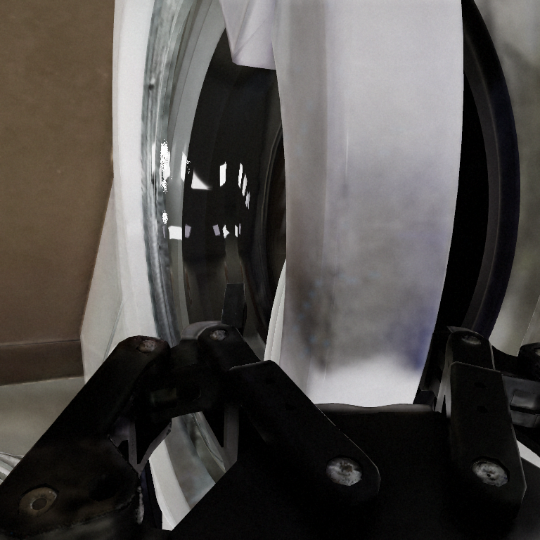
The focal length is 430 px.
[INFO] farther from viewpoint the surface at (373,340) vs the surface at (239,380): surface at (373,340)
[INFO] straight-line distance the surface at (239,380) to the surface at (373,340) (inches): 2
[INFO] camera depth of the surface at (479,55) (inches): 8
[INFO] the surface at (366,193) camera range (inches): 4
